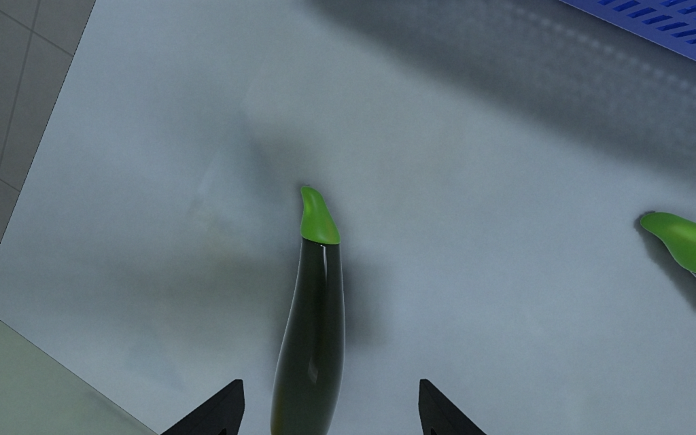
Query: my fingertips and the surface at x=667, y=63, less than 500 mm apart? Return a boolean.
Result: true
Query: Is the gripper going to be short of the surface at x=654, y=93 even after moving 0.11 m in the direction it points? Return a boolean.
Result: false
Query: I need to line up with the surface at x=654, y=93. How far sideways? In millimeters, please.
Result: Lining my fingers up with the surface at x=654, y=93 takes a sideways move of 170 mm right.
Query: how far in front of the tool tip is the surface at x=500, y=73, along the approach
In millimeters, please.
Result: The forward distance from the fingertips along the gripper's pointing direction to the surface at x=500, y=73 is 69 mm.
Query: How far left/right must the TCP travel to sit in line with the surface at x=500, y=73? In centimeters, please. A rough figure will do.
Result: The left-right offset of the surface at x=500, y=73 with respect to the end effector is 9 cm right.
